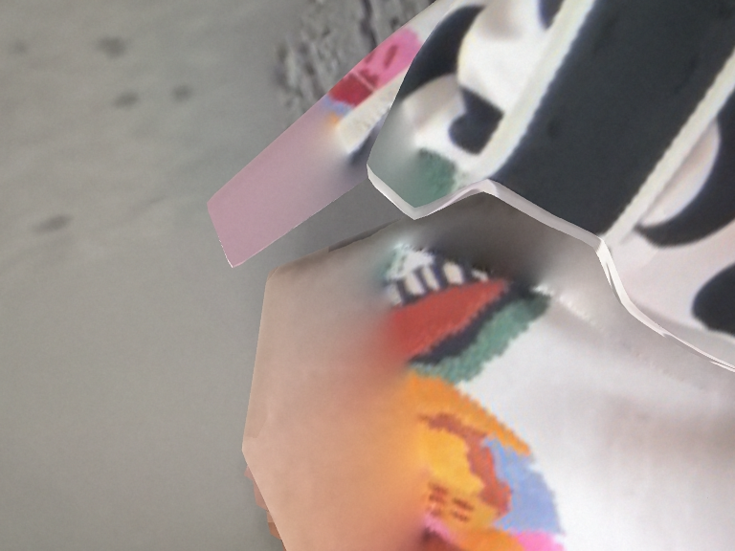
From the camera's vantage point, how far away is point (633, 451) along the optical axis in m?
0.419

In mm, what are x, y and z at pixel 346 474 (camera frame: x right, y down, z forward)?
(-6, 57, 422)

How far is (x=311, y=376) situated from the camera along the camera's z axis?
416mm

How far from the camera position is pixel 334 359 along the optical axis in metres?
0.415

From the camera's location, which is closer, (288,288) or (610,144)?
(610,144)

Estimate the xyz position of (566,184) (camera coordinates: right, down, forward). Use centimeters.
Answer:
(4.2, -1.9, 31.1)

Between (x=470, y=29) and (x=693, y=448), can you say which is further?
(x=693, y=448)

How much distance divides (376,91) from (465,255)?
5.9cm

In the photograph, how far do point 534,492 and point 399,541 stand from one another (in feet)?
0.143

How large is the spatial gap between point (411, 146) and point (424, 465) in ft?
0.438

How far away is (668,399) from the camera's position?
1.361ft

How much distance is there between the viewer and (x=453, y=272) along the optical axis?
0.409 metres

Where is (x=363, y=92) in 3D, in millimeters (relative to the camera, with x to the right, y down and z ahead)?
(-1, -54, 433)

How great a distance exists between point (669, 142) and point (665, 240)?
34mm

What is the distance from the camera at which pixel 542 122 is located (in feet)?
1.004

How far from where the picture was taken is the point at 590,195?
1.026 ft

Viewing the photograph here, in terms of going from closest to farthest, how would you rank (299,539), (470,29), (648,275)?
(470,29) < (648,275) < (299,539)

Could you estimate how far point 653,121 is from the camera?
12.09 inches

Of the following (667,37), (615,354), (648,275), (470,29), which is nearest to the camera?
(667,37)

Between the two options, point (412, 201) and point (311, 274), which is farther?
point (311, 274)

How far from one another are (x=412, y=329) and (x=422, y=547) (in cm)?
7.0

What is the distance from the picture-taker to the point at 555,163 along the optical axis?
0.308 metres

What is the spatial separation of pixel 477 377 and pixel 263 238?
0.232 ft
